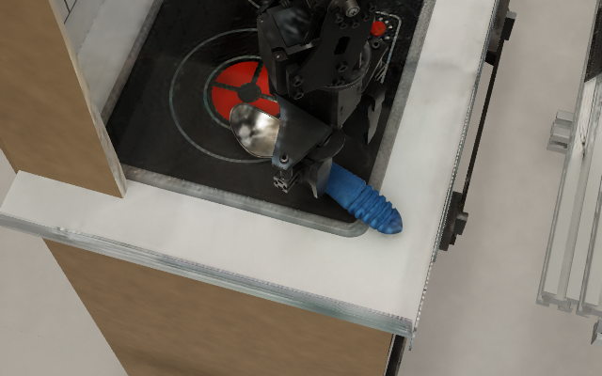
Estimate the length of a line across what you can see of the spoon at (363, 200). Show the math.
True size ≈ 2.2 cm
Edge pixels: (353, 214), (373, 188)
Size in the image = √((373 - 353)² + (214 - 188)²) = 33 px
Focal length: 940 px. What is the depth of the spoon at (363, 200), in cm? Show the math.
Distance from the camera = focal length · true size / size in the image = 940 · 2.2 / 33 = 62.7 cm
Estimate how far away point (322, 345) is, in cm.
69.9
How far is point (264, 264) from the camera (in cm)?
57.7
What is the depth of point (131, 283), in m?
0.703
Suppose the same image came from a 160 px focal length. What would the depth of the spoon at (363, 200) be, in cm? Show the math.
Distance from the camera = focal length · true size / size in the image = 160 · 2.2 / 33 = 10.7 cm
